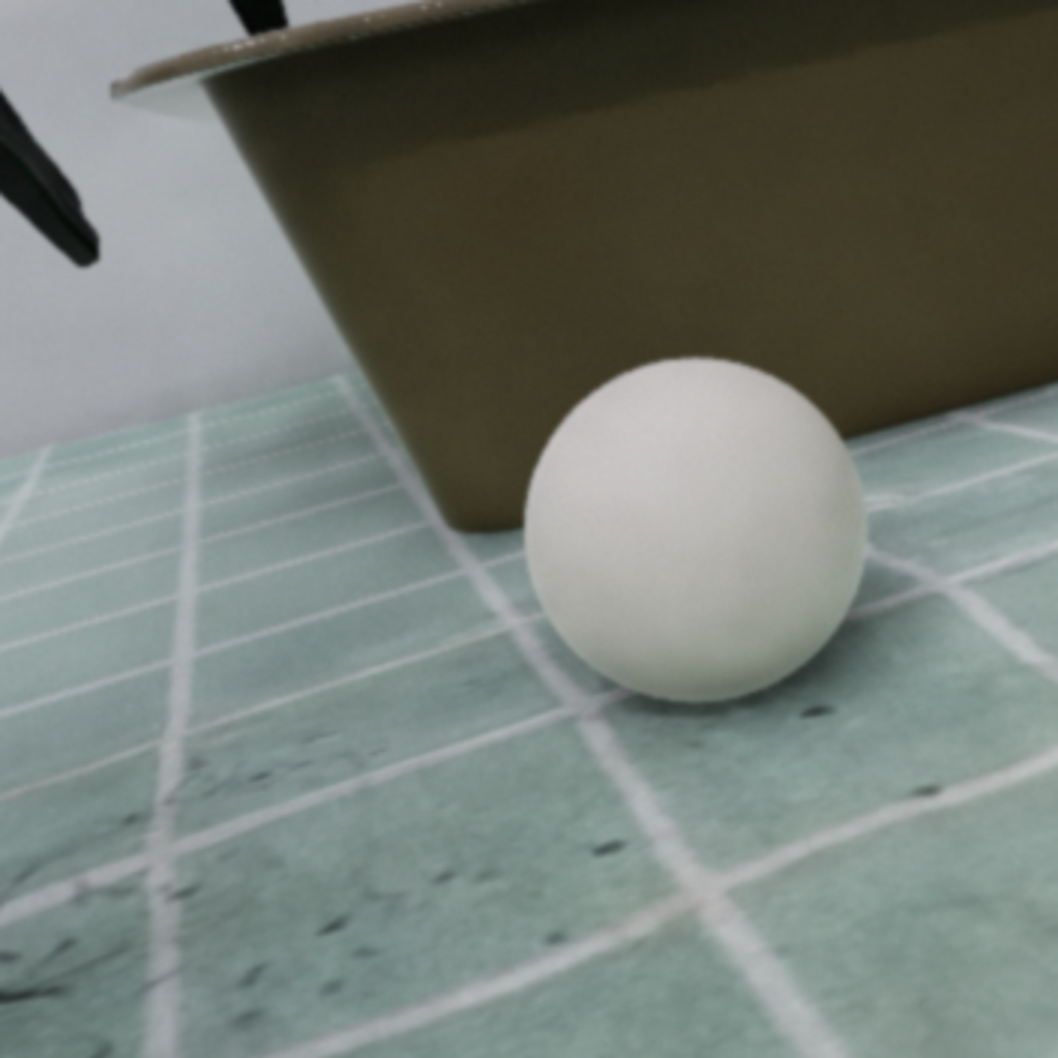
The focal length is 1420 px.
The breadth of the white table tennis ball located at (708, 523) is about 4 cm.
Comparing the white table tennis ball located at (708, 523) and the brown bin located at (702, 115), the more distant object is the brown bin.
